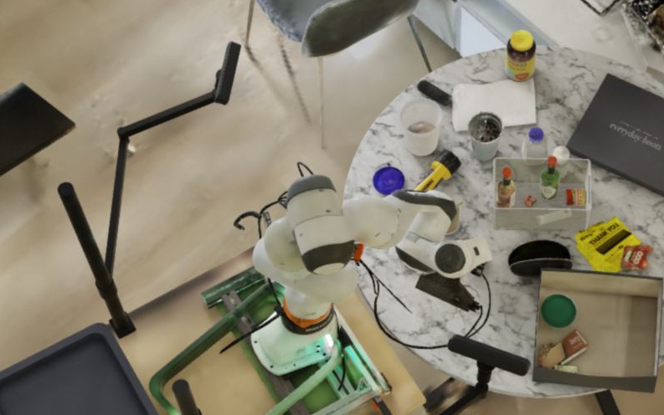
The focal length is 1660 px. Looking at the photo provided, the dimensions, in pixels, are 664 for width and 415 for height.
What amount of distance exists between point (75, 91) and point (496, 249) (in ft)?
5.965

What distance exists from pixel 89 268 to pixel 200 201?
1.355 feet

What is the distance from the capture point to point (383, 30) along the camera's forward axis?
560.5 centimetres

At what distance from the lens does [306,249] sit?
11.621 feet

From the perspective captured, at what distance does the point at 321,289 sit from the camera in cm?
383.7

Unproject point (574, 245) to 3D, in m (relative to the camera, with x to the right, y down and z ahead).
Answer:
(0.639, 0.100, 4.368)

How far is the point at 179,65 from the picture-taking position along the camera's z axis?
18.326 feet

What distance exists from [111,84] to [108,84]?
0.47 inches

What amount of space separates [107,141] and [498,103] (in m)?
1.482

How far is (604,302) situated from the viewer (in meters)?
4.284

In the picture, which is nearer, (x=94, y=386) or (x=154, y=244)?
(x=94, y=386)

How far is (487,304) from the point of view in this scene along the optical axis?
4.304m

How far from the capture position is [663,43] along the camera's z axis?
15.492ft

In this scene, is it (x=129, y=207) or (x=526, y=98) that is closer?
(x=526, y=98)

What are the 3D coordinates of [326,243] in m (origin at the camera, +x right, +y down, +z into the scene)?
(-0.012, 0.077, 3.525)

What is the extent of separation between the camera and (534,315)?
14.046ft

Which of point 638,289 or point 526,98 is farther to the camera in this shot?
point 526,98
